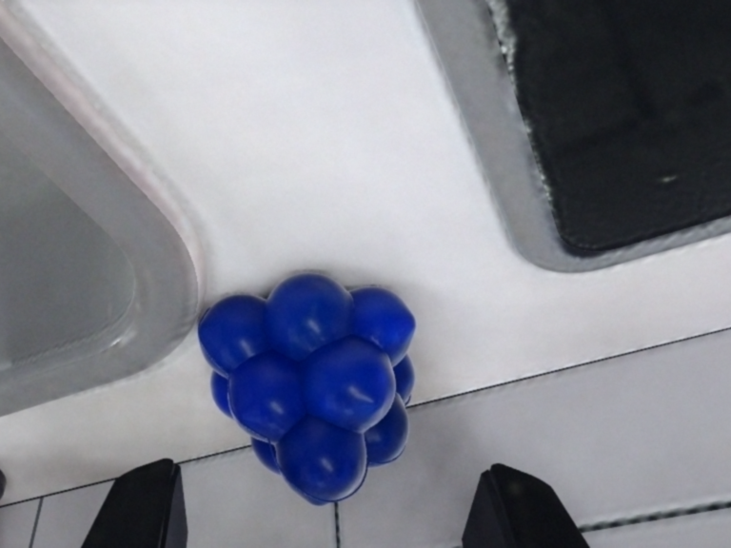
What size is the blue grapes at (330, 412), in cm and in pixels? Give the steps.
Real span ~ 4.1 cm
Edge pixels: (287, 277), (356, 490)
Span in pixels = sqrt((356 - 287)**2 + (490 - 277)**2) = 224 px
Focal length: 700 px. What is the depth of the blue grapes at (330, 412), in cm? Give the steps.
Depth = focal length * real span / span in pixels = 700 * 4.1 / 224 = 12.8 cm
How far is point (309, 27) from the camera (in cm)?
9.8
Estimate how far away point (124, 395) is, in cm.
17.3
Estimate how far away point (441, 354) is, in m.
0.159
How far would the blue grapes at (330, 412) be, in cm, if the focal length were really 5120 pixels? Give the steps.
Depth = focal length * real span / span in pixels = 5120 * 4.1 / 224 = 93.7 cm
